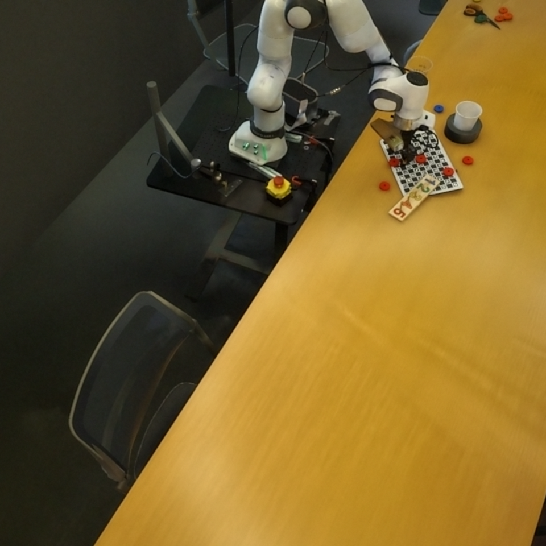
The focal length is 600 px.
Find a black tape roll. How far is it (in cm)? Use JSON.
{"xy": [462, 136], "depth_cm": 216.1}
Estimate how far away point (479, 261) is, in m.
1.903
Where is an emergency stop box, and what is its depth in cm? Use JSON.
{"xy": [279, 191], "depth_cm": 217.0}
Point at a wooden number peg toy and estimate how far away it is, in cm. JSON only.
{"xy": [415, 199], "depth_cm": 203.8}
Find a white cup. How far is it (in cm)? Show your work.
Pixel: (463, 110)
Edges: (466, 130), (470, 101)
Apparent span = sqrt((470 - 466)^2 + (130 - 101)^2) = 29 px
True span ≈ 10.5 cm
Depth = focal length * true span / apparent span = 600 * 10.5 / 29 = 217.2 cm
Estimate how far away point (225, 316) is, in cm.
301.9
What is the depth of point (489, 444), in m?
1.583
